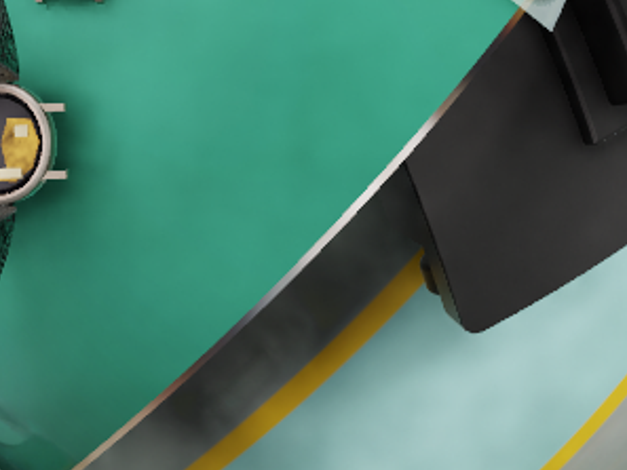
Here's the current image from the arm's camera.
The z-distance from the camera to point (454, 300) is 70.8 centimeters.
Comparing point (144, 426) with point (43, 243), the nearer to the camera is point (43, 243).
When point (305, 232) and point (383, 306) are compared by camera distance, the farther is point (383, 306).
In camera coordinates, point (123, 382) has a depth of 20.0 centimeters.
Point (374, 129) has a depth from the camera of 19.6 centimeters.
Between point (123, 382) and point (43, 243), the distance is 6.3 centimeters.
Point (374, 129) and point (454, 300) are 55.3 centimeters apart.
